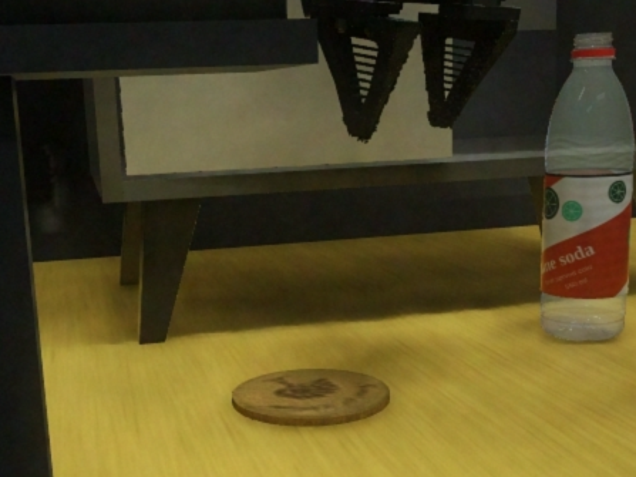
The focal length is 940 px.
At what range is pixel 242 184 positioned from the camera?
2.421 feet

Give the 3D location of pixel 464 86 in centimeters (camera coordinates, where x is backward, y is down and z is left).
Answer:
(-64.8, -10.1, -9.8)

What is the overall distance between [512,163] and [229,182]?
23.9 centimetres

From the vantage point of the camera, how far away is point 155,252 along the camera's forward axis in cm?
75.1

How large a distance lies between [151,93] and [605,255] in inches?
14.10

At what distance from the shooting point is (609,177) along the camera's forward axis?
0.697 m

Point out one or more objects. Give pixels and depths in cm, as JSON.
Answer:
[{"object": "round cork coaster", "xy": [315, 396], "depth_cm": 59.0}, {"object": "clear bottle", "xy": [582, 198], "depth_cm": 70.0}]

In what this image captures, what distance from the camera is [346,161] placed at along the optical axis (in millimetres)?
749

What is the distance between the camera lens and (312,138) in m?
0.740

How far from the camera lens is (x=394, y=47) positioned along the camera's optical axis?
54.7cm

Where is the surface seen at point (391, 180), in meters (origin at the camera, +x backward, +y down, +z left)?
(-0.770, -0.046, -0.059)

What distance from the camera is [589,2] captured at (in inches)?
41.52

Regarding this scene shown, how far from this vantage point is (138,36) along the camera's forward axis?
252 mm
